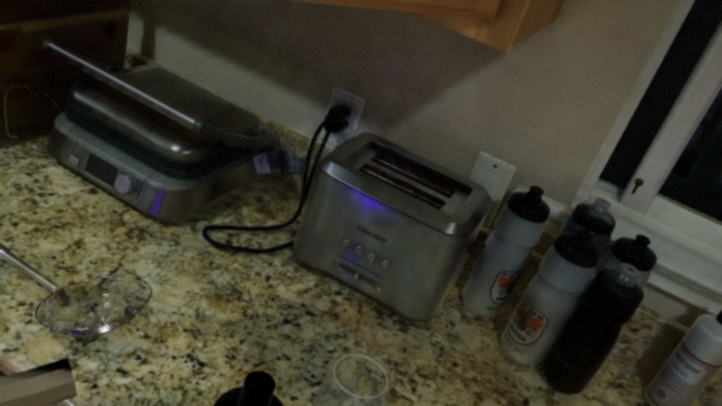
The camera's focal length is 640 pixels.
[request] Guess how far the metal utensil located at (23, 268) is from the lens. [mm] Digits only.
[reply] 852
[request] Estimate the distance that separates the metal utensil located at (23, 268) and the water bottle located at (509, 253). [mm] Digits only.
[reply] 704
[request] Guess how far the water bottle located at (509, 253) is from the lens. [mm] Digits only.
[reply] 1007
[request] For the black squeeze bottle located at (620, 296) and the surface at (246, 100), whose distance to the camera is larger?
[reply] surface at (246, 100)
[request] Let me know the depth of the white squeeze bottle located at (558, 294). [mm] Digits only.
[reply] 927
